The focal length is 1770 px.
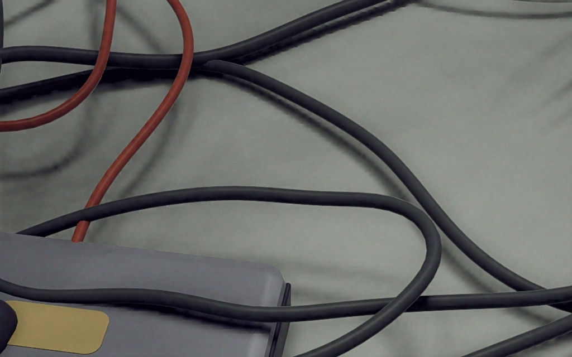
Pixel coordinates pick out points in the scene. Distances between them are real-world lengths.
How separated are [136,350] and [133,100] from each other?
5.21 inches

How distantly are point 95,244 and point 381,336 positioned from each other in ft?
0.274

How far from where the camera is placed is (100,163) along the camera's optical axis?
1.799 ft

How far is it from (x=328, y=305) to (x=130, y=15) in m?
0.182

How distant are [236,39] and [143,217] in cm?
9.4

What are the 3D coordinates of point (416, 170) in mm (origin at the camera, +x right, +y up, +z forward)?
(40, 2, 546)

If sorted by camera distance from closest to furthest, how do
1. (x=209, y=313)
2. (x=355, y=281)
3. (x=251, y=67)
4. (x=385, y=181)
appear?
(x=209, y=313)
(x=355, y=281)
(x=385, y=181)
(x=251, y=67)

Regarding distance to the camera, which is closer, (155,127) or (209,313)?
(209,313)

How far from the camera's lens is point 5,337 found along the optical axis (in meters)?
0.461

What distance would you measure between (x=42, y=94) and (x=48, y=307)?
0.121 metres

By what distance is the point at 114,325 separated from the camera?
0.467 meters

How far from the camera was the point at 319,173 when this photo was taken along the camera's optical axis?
545mm

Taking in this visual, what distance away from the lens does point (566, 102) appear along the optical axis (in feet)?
1.876

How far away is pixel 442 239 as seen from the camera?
20.55 inches

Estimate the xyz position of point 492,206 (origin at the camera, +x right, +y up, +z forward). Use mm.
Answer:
(62, -8, 533)

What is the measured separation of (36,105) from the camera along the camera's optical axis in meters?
0.571

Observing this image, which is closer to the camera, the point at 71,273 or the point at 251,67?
the point at 71,273

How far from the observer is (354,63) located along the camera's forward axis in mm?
588

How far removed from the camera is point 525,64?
0.587 metres

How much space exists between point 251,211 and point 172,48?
3.42 inches

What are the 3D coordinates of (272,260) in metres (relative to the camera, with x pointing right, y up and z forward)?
(-0.004, -0.024, 0.515)

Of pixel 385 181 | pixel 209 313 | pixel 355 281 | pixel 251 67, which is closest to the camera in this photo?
pixel 209 313

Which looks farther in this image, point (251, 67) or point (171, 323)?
point (251, 67)
